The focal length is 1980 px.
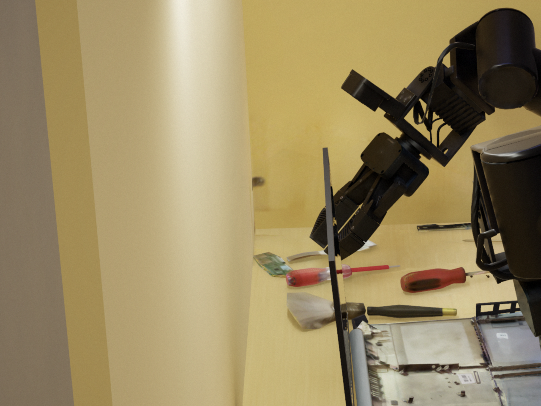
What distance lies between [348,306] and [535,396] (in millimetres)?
319

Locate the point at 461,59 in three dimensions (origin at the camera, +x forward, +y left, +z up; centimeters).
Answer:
(255.4, -24.7, 18.5)

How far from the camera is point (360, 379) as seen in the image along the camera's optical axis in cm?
224.7

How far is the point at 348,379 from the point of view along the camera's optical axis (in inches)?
81.45

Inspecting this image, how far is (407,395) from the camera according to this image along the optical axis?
224.8 centimetres

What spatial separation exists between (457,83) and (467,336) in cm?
34.2

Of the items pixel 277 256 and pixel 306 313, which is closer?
pixel 306 313

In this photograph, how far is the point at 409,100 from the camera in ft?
8.29

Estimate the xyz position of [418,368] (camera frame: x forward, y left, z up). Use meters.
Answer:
(2.301, -0.172, -0.192)

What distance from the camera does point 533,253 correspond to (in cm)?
177.6

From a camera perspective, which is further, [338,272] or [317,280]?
[317,280]

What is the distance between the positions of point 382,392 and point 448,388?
7.6 cm

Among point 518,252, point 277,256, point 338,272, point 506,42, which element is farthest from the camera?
point 277,256

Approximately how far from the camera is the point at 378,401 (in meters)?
2.24

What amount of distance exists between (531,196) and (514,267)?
76 millimetres

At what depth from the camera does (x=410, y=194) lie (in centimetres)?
254.6

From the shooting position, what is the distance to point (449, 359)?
2328 millimetres
